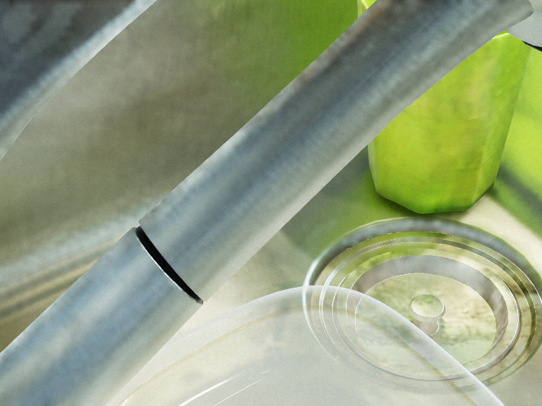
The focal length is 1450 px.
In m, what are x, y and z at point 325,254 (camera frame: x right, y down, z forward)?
(0.027, 0.026, 0.712)

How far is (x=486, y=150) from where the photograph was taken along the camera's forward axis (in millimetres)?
704

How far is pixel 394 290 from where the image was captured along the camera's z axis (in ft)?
2.319

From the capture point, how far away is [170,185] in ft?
2.344

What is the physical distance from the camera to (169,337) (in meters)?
0.377

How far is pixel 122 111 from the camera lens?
2.205ft

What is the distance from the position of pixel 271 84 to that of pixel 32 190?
135 mm

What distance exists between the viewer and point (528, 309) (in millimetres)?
686

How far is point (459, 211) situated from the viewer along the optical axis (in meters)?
0.734

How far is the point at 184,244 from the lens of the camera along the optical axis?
36.5 cm

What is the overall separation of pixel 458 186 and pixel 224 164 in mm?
363

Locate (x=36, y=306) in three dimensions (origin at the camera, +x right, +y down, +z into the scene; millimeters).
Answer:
(-109, 48, 673)

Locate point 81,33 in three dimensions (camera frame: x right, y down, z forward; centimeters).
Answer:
(-4.0, -3.6, 30.7)

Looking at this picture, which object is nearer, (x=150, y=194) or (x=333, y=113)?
(x=333, y=113)

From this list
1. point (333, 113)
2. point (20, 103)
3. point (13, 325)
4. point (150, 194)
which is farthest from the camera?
point (150, 194)

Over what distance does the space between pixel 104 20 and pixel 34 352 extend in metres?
0.103

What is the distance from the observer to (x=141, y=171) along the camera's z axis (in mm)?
699

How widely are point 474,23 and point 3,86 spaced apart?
123 mm

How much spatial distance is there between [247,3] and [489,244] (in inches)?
6.71

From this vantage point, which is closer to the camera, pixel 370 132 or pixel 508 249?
pixel 370 132

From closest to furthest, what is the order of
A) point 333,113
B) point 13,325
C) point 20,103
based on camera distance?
point 20,103
point 333,113
point 13,325

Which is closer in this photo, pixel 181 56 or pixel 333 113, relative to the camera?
pixel 333 113

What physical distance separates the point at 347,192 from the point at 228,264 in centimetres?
37.6
